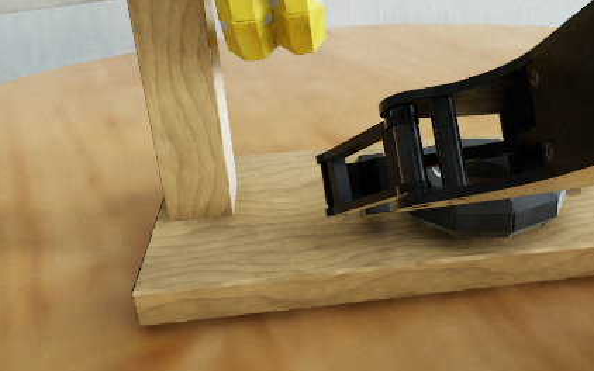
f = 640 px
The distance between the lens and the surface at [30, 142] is 34.7 centimeters.
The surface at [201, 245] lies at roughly 20.7 centimeters from the camera.
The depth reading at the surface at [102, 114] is 38.2 centimeters.
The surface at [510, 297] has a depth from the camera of 18.7 centimeters.
